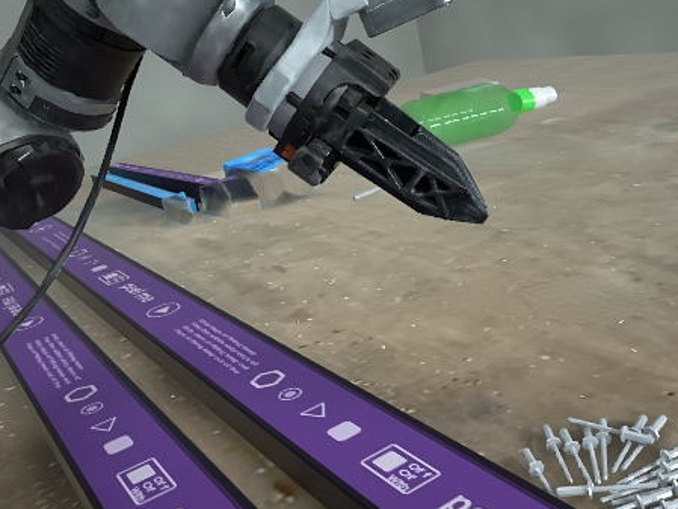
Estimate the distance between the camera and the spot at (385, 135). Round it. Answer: approximately 0.37m
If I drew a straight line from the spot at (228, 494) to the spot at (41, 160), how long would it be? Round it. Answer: approximately 0.20m
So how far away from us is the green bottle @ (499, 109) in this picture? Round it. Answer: approximately 0.99m
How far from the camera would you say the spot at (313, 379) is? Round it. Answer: approximately 0.44m
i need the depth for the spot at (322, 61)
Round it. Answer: approximately 0.37m
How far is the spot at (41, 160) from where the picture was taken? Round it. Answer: approximately 0.43m
